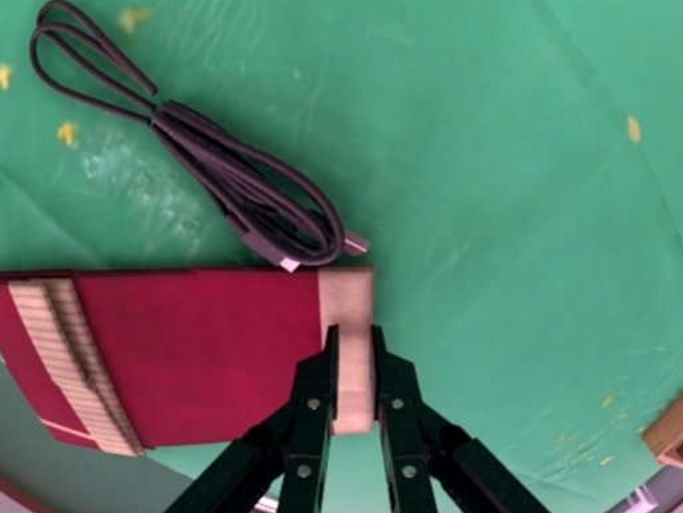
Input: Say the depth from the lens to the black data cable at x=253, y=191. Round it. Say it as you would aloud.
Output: Fourteen centimetres
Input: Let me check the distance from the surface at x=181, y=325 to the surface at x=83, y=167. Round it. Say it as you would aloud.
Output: Nine centimetres
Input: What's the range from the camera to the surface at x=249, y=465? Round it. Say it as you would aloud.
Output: Nine centimetres
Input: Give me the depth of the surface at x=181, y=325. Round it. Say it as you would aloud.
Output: Seventeen centimetres
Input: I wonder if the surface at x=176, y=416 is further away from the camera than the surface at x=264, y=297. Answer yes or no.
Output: Yes
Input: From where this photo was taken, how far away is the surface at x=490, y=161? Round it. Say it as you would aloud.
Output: Sixteen centimetres
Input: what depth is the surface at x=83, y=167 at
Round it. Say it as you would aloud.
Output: Fourteen centimetres
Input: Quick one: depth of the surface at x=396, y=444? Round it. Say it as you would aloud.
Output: Ten centimetres
